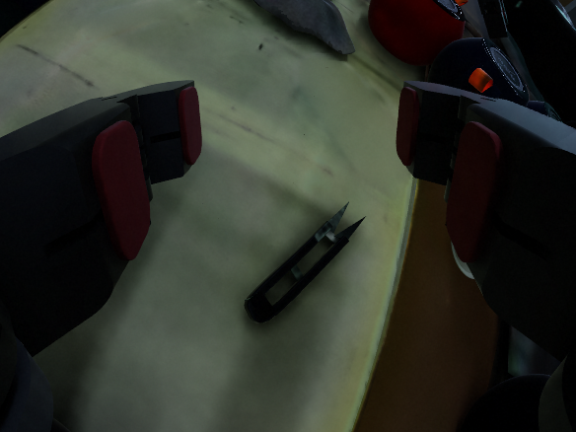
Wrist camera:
Checking: how far is the spot at pixel (10, 355) from my camera right now?
A. 16.4 centimeters
B. 35.3 centimeters
C. 7.7 centimeters
D. 3.6 centimeters
D. 3.6 centimeters
Identify whichever of the spot at pixel (181, 334) and the red round speaker seen at (434, 19) lies farther from the camera.
A. the spot at pixel (181, 334)
B. the red round speaker seen at (434, 19)
B. the red round speaker seen at (434, 19)
For this image, determine the depth of the spot at pixel (388, 374).
A. 21.7 centimeters
B. 91.4 centimeters
C. 35.0 centimeters
D. 56.6 centimeters
A. 21.7 centimeters
camera to the spot at pixel (310, 411) distance pls
A. 19.6 centimeters
B. 28.4 centimeters
C. 41.1 centimeters
D. 13.6 centimeters
A. 19.6 centimeters
Compare the depth of the spot at pixel (240, 69) and the spot at pixel (234, 286); which is closer to the camera?
A. the spot at pixel (234, 286)
B. the spot at pixel (240, 69)
A. the spot at pixel (234, 286)
